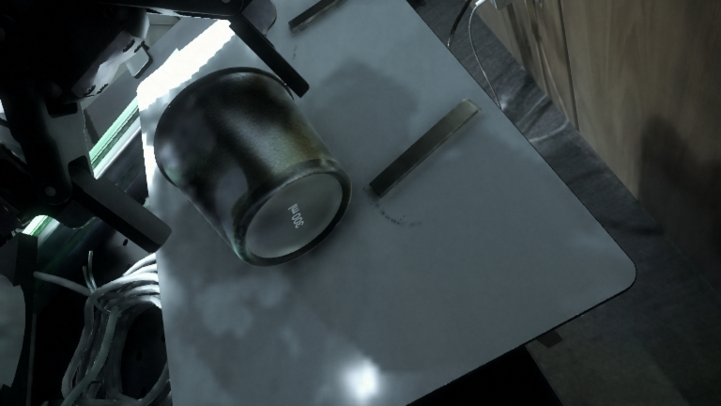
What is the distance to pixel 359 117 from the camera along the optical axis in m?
0.222

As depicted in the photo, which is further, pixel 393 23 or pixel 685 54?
pixel 685 54

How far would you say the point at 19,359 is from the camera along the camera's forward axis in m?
0.286

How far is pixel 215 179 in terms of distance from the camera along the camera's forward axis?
0.162 metres

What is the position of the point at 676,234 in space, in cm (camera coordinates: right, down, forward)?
(56.8, 5.7, 76.3)

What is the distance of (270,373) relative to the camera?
186mm

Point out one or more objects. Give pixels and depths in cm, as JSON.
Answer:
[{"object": "steel cup", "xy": [257, 143], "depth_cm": 16.2}]

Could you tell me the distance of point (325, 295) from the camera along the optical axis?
0.189 metres

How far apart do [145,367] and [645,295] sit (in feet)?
2.785

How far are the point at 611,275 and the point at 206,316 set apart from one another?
181mm

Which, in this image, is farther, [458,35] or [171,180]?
[458,35]

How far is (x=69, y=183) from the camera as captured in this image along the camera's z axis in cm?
16.9

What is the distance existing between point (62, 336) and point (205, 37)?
0.268 m

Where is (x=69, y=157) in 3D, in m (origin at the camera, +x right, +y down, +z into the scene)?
(-0.117, -0.018, 0.170)

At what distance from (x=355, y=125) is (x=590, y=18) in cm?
51.8

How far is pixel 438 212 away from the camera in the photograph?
180 mm

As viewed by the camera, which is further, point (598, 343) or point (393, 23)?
point (598, 343)

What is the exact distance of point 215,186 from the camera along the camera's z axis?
162mm
